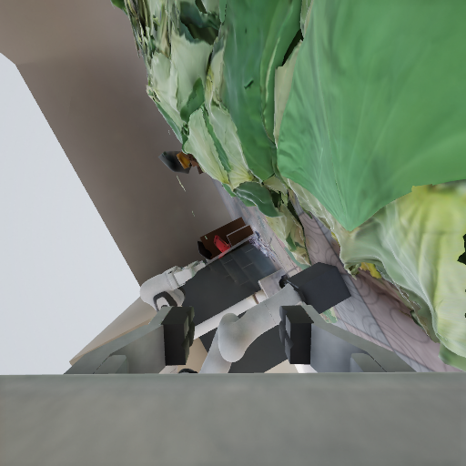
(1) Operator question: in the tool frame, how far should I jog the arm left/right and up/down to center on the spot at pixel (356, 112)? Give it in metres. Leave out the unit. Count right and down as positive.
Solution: [+0.128, -0.160]
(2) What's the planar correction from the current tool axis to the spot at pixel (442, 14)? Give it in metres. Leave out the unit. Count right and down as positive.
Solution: [+0.121, -0.169]
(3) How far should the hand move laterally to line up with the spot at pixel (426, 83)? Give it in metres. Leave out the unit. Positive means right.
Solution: +0.126
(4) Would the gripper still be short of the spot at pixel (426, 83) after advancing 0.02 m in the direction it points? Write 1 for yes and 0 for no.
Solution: 1
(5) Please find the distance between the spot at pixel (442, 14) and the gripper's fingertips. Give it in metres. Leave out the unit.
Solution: 0.210
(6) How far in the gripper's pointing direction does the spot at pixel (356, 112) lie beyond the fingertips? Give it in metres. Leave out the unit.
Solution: 0.114
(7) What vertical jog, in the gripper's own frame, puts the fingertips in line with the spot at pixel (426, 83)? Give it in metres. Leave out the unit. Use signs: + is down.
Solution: -0.139
